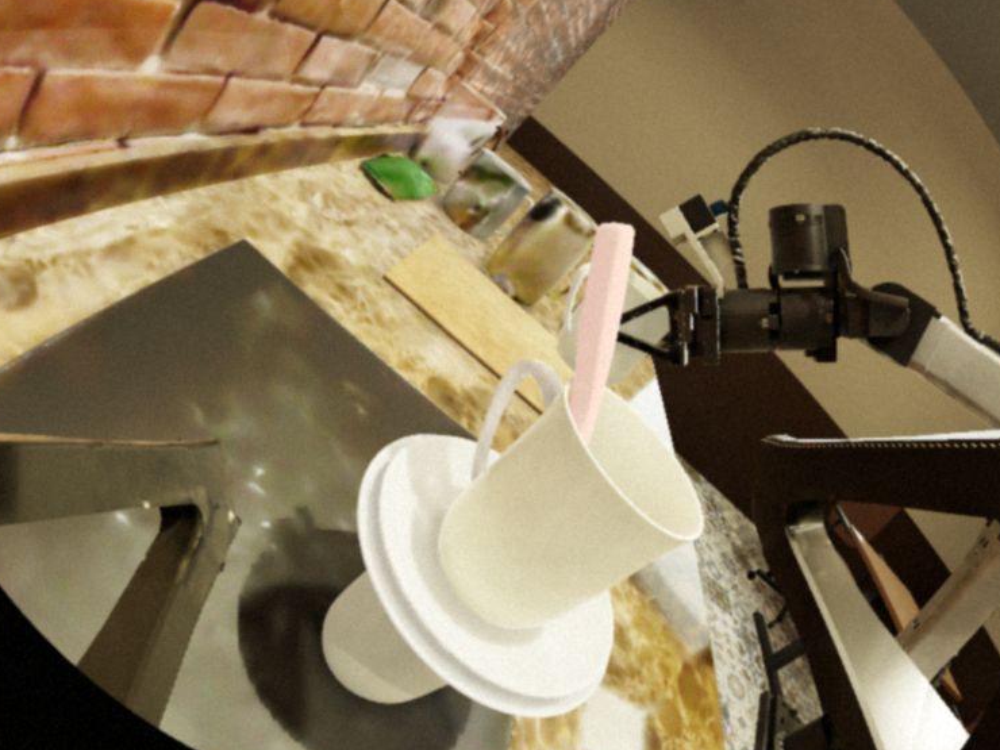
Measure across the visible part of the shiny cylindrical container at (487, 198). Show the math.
True span ≈ 16.0 cm
Edges: (460, 230), (514, 169)
Span in the image = √((514 − 460)² + (230 − 169)²) = 81 px
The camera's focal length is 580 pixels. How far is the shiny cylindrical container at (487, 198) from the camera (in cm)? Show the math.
Distance from the camera = focal length × true span / span in the image = 580 × 16.0 / 81 = 114.6 cm
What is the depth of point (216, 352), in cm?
41.2
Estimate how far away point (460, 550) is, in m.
0.236
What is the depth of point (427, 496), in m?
0.282
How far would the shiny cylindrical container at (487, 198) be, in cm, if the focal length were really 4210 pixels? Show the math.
Distance from the camera = focal length × true span / span in the image = 4210 × 16.0 / 81 = 831.6 cm
